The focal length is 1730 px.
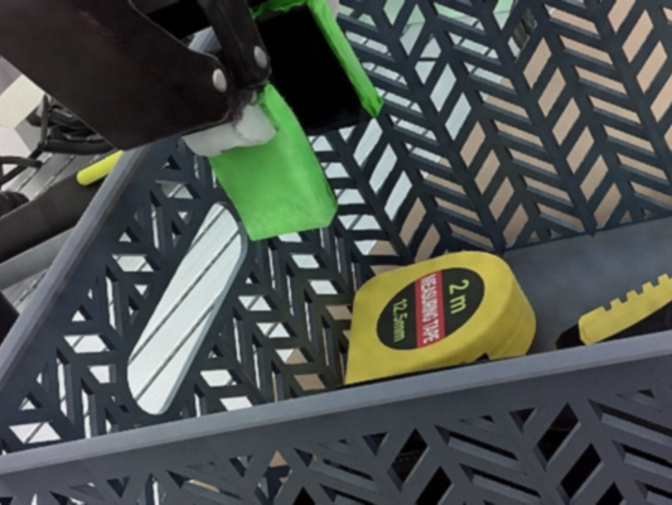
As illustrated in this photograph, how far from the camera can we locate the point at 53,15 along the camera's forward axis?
1.147 feet

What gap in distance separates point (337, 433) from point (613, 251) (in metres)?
0.231

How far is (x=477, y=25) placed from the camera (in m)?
1.061

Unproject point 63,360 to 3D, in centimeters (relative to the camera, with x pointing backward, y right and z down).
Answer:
(-45.5, -7.2, 2.8)

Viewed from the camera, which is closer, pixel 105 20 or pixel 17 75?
pixel 105 20

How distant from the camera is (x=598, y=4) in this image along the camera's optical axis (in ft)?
1.705

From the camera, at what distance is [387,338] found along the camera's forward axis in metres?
0.546

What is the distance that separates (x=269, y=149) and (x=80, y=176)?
664 millimetres

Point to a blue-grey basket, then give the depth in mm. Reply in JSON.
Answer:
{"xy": [610, 259], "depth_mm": 565}

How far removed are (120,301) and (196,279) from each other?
1.660ft

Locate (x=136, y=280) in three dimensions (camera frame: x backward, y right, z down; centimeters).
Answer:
(-48.6, -5.6, 0.8)

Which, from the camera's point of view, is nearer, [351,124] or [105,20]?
[105,20]

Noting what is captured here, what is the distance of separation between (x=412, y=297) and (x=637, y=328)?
0.370 feet

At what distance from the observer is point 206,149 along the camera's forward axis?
40.6 centimetres

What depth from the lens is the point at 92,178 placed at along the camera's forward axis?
1063 mm

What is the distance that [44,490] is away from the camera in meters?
0.399

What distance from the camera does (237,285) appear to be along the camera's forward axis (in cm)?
52.6

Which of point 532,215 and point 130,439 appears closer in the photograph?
point 130,439
